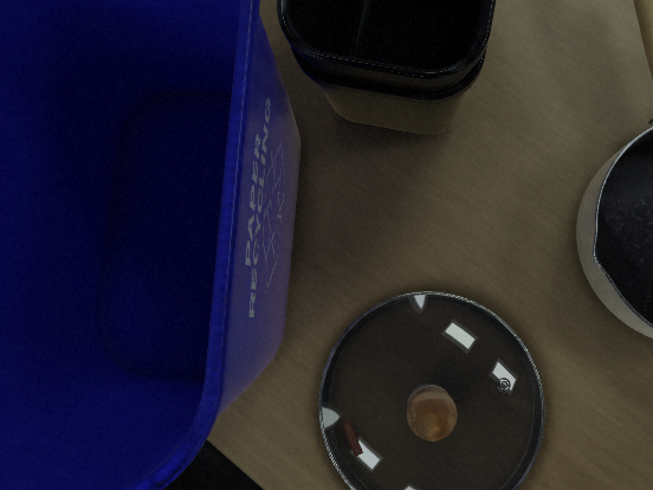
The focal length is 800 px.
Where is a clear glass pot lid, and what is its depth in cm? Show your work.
Pixel: (438, 381)
Edges: (318, 403), (543, 403)
Apparent size = 543 - 318 = 225 px
Real size ≈ 17.0 cm
Distance from the camera = focal length × real size / apparent size = 800 × 17.0 / 225 = 60.4 cm
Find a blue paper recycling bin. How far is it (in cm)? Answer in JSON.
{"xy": [98, 243], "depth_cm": 64.3}
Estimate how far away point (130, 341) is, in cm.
63.9
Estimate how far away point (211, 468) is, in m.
1.327
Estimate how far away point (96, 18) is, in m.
0.539
